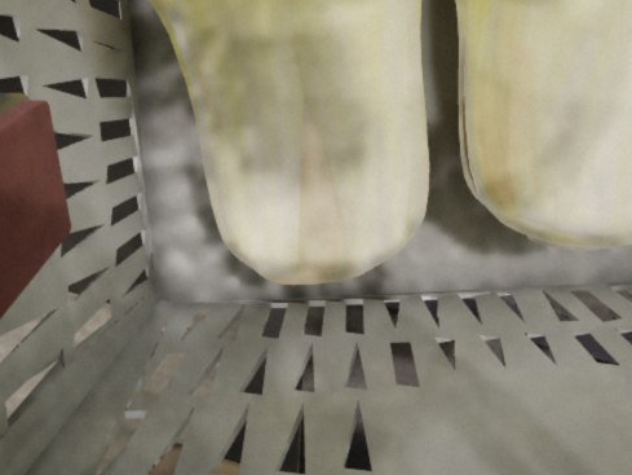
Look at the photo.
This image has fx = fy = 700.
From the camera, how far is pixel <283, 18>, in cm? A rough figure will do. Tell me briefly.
Pixel <283, 18> sits about 19 cm away.
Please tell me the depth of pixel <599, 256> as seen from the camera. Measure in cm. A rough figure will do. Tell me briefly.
The depth is 29 cm.
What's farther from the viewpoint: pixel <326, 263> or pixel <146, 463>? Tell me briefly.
Pixel <326, 263> is deeper.
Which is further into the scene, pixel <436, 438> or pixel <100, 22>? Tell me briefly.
That would be pixel <100, 22>.
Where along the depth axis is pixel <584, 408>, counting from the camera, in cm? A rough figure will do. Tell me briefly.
19 cm or so.
